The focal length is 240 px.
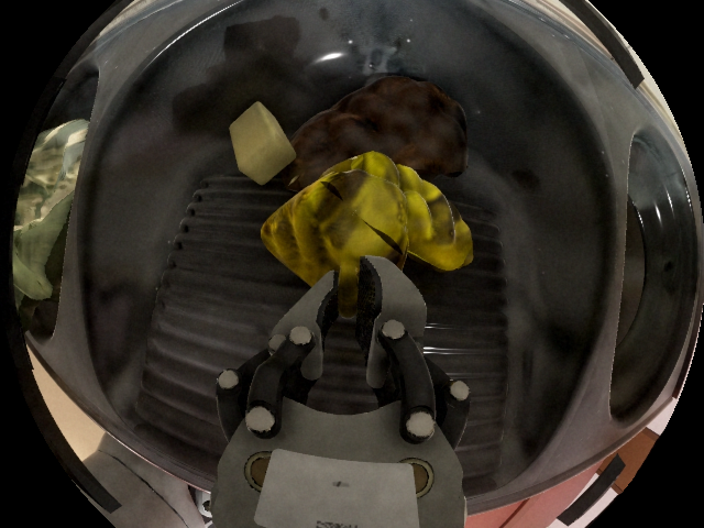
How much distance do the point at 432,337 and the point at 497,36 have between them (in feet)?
0.879

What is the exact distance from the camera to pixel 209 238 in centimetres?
19.7

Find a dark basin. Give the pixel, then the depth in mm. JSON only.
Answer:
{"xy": [600, 377], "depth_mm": 118}

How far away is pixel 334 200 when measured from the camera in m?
0.124

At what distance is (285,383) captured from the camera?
2.59 inches

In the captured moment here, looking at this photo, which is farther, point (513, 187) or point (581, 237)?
point (513, 187)

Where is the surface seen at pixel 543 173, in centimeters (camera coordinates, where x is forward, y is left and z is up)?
(17.5, -18.7, 8.9)

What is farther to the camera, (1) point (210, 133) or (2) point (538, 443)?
(1) point (210, 133)

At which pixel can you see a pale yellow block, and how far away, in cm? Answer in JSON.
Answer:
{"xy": [264, 135], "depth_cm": 17.8}

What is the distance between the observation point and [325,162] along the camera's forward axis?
0.635 ft

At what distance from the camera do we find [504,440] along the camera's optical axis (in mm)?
152

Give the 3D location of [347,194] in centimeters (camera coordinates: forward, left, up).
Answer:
(12.7, 0.3, 3.7)

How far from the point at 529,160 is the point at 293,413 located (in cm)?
27.3

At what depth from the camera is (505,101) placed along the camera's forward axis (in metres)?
0.165

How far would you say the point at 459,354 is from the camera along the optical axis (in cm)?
17.9

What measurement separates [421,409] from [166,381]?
22.5 centimetres

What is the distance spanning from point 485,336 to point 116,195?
37.0 centimetres

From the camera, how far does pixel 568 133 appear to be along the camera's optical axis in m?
0.134
